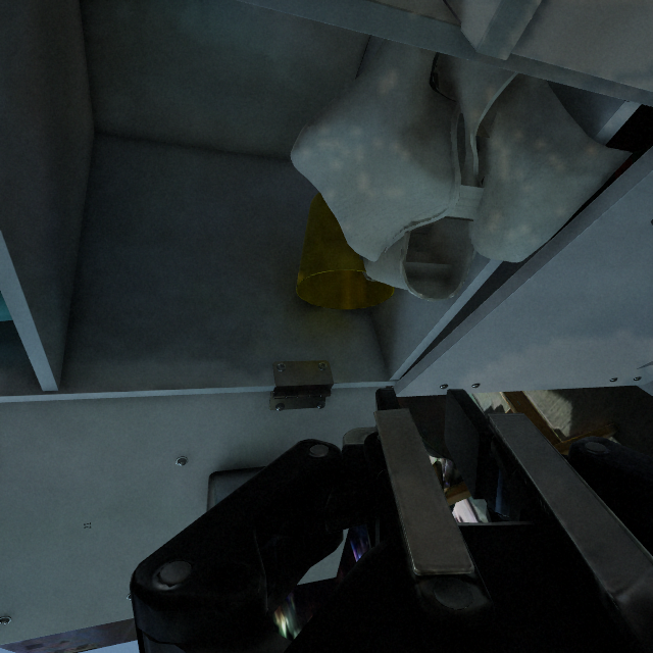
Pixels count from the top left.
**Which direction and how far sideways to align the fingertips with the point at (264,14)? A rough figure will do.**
Left 0.09 meters

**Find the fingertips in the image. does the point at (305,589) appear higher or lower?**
Lower

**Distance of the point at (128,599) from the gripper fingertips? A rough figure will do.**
0.38 meters

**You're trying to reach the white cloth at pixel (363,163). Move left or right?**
Left

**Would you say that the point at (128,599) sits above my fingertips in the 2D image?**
No

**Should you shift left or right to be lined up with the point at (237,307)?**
Left

